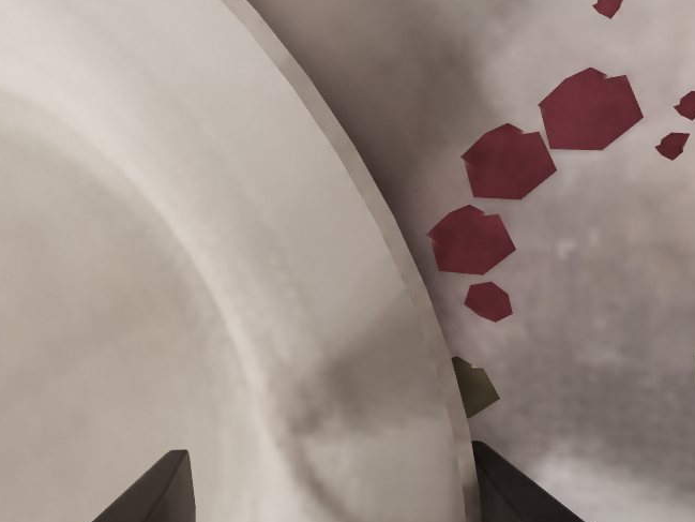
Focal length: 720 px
**The point at x=21, y=312 or the point at x=660, y=147: which one is farther away from the camera? Tell me briefly.**
The more distant is the point at x=21, y=312.

**Between the point at x=191, y=98 and the point at x=286, y=485, which is further from where the shot was taken? Tell me briefly.**
The point at x=286, y=485 lies farther out.

**For this image, determine the depth of the point at x=337, y=124. Tell me briefly.**
It's about 88 mm away.

**Let me know the depth of the point at x=591, y=110. Tell me briefly.**
102 mm or so.

**what is distance of the point at x=238, y=373 to the camera
Tell me briefly.**
I'd estimate 132 mm.

